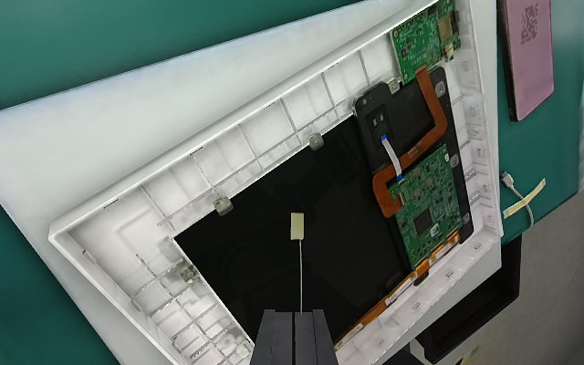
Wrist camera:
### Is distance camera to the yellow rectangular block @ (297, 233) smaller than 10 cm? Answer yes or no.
No.

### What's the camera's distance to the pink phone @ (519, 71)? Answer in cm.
34.8 cm.

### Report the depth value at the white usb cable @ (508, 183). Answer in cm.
39.4 cm.

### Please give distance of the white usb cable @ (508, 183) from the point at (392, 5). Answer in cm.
25.7 cm.

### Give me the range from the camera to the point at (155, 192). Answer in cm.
19.9 cm.

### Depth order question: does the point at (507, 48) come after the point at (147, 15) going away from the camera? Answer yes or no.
Yes.

